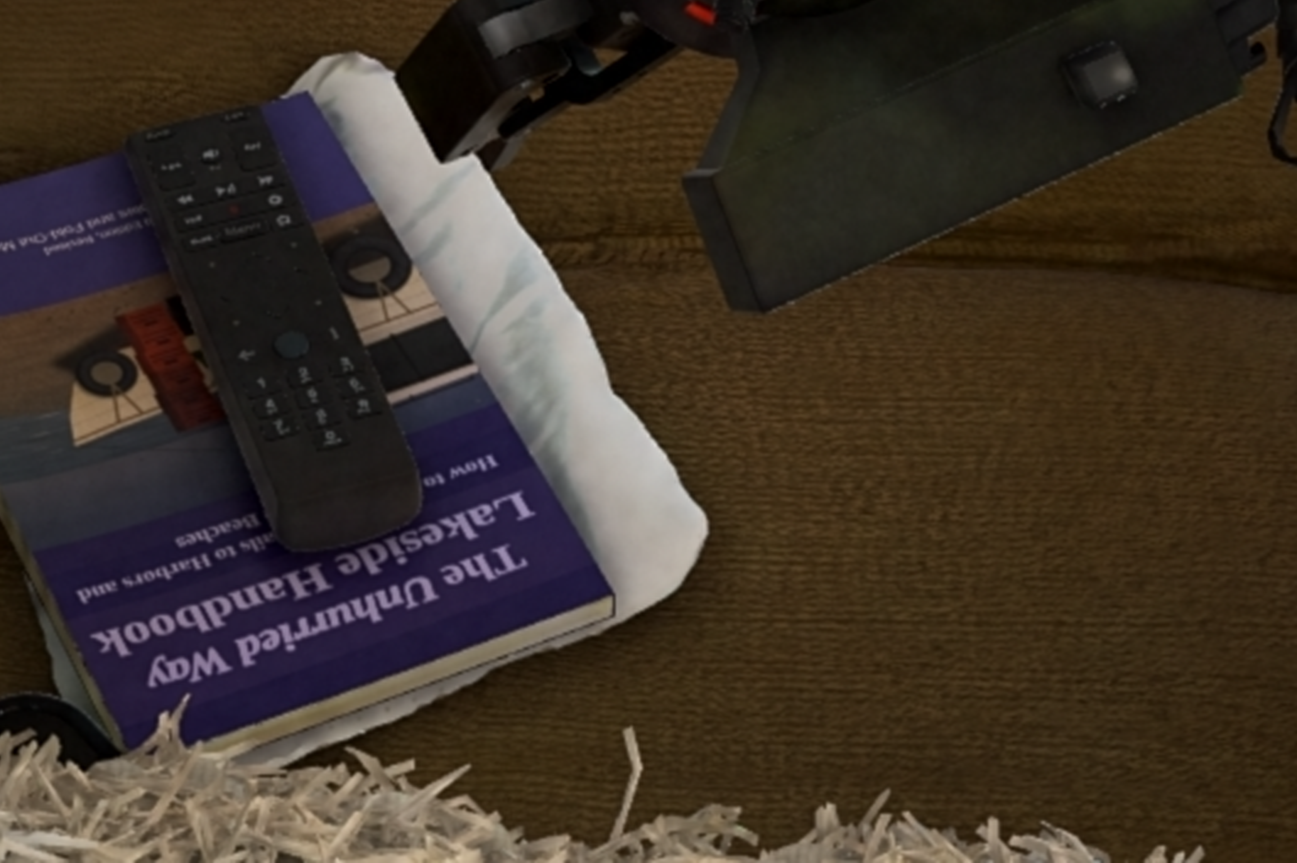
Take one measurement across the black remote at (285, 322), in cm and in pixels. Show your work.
Real span: about 4.6 cm
Edge pixels: (203, 355), (344, 299)
Span in the image = sqrt((344 - 203)^2 + (355 - 299)^2) = 152 px
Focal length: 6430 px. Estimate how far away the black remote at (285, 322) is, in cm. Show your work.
Distance from the camera = focal length * real span / span in the image = 6430 * 4.6 / 152 = 194.6 cm
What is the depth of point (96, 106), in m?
2.065
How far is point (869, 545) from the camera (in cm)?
196.2
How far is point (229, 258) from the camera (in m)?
1.974
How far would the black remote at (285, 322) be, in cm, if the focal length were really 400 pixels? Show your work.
Distance from the camera = focal length * real span / span in the image = 400 * 4.6 / 152 = 12.1 cm
